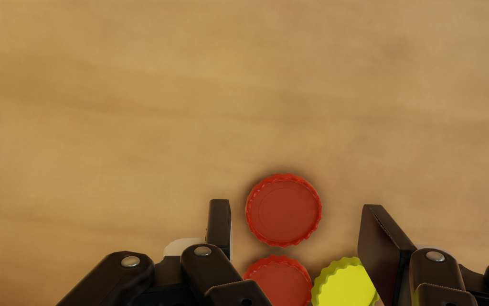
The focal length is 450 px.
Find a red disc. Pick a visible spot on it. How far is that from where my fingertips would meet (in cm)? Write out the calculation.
Where the fingertips would meet: at (293, 222), depth ≈ 17.2 cm
Red disc: at (288, 221), depth ≈ 18.9 cm
Forward = object depth − fingertip depth = 18.9 − 17.2 = 1.7 cm
Right of the fingertips ≈ 0.0 cm
Down from the fingertips ≈ 0.2 cm
Total distance = √(forward² + right² + down²) = √(1.7² + 0.0² + 0.2²) = 1.7 cm
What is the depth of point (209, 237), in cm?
13.5
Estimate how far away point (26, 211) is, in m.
0.185
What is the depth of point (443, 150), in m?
0.189
